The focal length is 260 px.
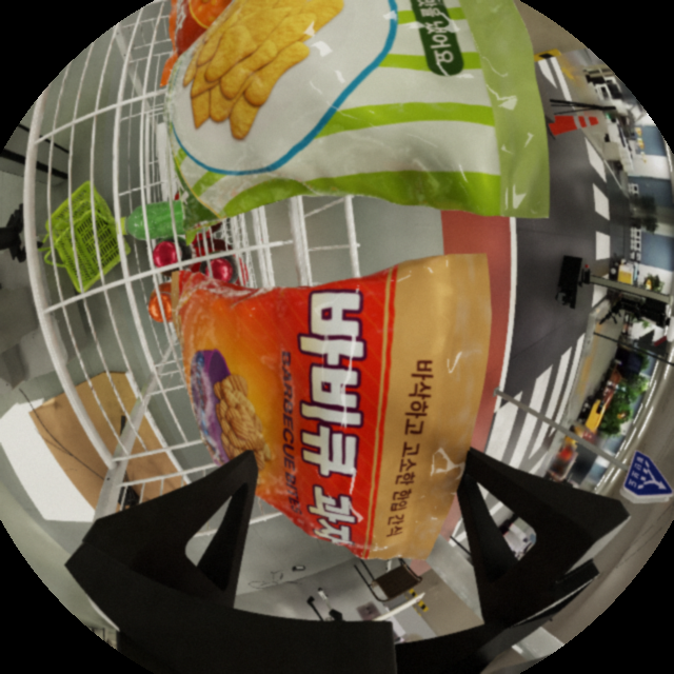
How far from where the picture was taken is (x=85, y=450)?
846 mm

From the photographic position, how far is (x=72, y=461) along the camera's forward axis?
809 millimetres

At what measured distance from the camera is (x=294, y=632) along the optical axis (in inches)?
0.89

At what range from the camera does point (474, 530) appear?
0.238ft

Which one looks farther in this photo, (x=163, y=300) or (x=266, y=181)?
(x=163, y=300)

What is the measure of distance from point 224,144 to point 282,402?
0.11 meters

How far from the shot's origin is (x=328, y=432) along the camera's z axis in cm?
9.8

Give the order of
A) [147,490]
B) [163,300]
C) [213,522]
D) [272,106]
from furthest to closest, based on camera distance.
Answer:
[213,522] > [147,490] > [163,300] > [272,106]

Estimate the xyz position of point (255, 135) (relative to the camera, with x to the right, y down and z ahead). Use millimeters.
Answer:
(-29, -70, 70)

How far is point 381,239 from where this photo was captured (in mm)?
1244

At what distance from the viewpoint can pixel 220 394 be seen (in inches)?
5.05

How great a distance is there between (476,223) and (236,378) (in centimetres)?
185.5

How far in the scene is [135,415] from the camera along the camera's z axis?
0.910 feet

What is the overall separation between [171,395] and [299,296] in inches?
48.41

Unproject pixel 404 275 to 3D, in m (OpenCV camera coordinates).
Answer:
(0.022, -0.020, 0.083)

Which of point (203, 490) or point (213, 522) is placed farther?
point (213, 522)

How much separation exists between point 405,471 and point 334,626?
79 millimetres
